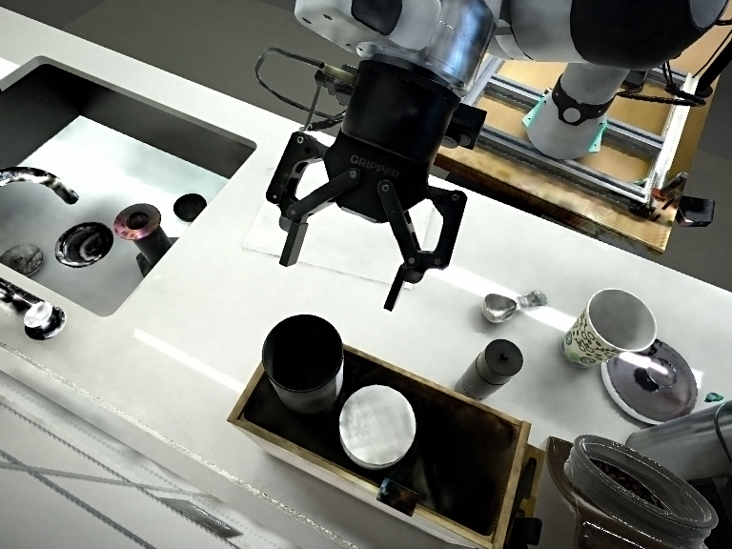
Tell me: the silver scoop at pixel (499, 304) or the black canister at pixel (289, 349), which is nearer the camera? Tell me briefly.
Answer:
The black canister sits closer.
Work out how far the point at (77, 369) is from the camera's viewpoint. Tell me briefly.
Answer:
Roughly 23.6 inches.
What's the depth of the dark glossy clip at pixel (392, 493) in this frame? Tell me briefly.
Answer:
Roughly 14.1 inches.
